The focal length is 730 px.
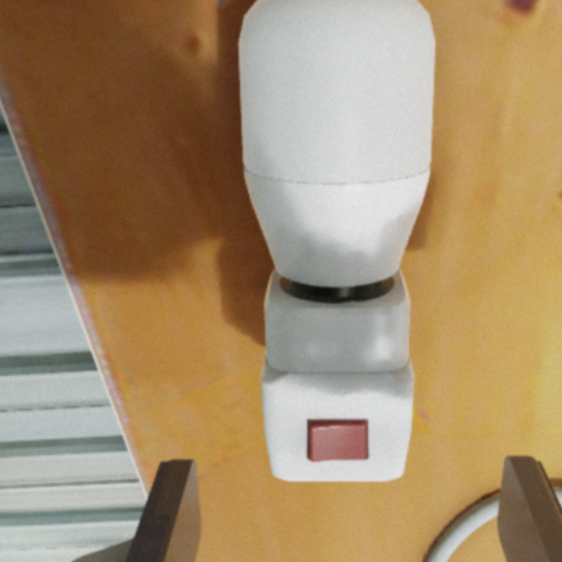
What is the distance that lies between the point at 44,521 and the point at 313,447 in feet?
0.67

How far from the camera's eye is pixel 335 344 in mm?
184

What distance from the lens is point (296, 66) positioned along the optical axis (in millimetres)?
161

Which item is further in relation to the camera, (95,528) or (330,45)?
(95,528)

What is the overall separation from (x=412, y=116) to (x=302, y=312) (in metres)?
0.05

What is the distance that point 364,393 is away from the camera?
186 mm

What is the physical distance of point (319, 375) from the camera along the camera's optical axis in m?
0.19

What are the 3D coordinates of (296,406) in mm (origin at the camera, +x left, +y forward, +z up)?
(-4, 189, -33)

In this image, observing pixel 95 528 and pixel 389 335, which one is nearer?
pixel 389 335

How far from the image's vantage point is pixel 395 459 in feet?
0.63

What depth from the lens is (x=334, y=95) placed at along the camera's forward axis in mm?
160

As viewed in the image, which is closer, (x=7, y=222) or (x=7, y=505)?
(x=7, y=222)

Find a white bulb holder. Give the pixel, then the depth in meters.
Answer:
(309, 424), 0.190 meters

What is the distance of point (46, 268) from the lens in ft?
0.85

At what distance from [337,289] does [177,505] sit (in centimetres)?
7.1

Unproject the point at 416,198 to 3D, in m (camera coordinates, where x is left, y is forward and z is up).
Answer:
(-0.033, 0.178, 0.020)

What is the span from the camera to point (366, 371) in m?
0.19

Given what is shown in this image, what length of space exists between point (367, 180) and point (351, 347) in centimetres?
4.4
